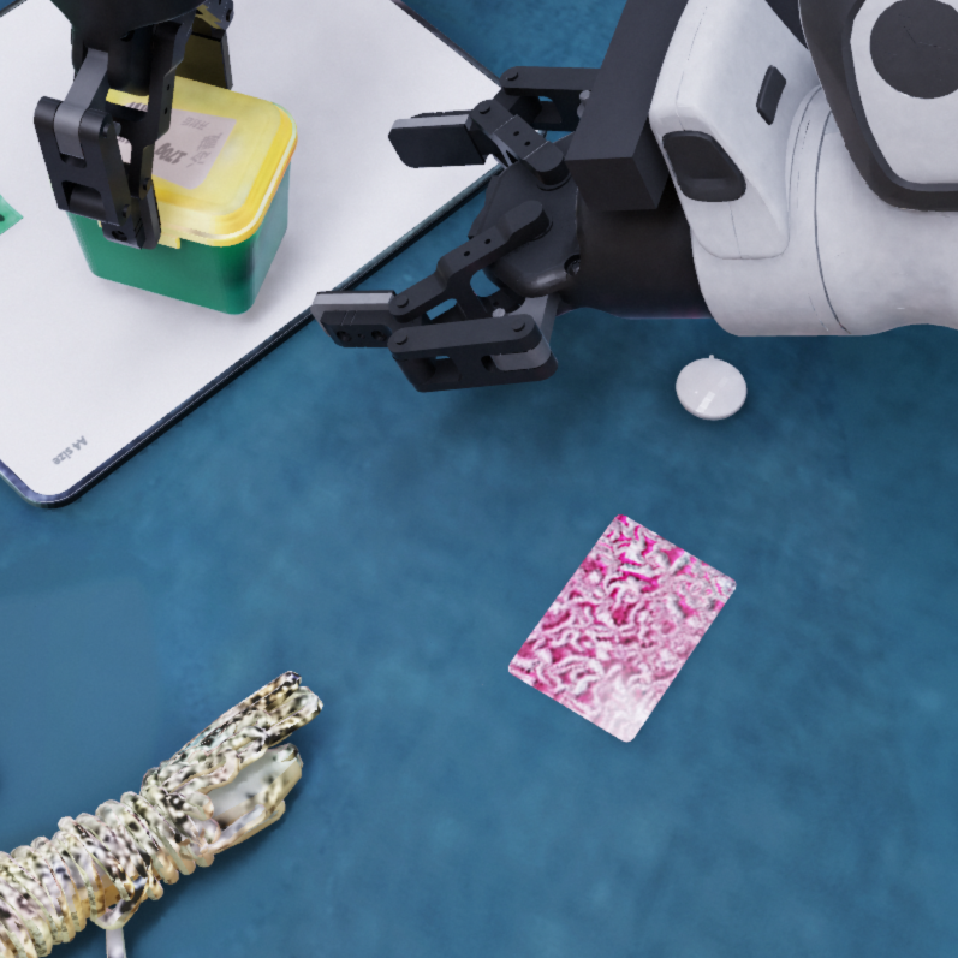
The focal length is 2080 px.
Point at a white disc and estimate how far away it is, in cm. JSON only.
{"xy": [695, 382], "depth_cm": 86.3}
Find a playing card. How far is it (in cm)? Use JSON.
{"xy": [612, 626], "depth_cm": 81.6}
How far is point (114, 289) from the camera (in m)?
0.884
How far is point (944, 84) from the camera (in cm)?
62.6
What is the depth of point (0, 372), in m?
0.862
